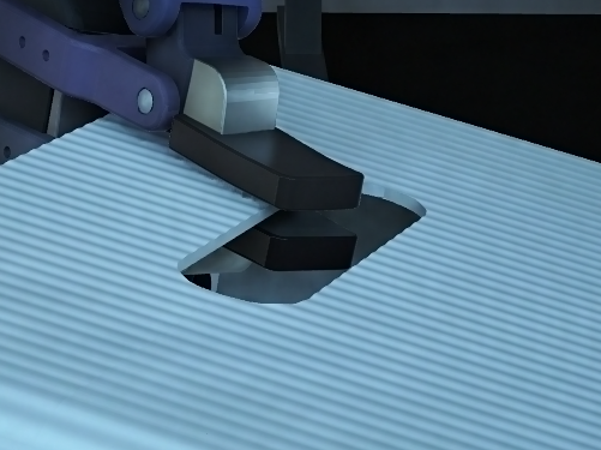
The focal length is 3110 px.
Need the closer of pixel (352, 183) and pixel (110, 360) to the camera.
Answer:
pixel (110, 360)
Judging from the image, how far is pixel (266, 435) from pixel (95, 161) (cm)?
Answer:
14
Quick one: depth of pixel (266, 435) (cm)?
Answer:
48
i need the depth for pixel (560, 159)
Report lengths in cm.
Answer:
69
Distance of pixel (185, 316) from the lens (cm)?
Answer:
53
Tell me the distance from the camera to pixel (95, 161). Report lengths in cm.
Answer:
61
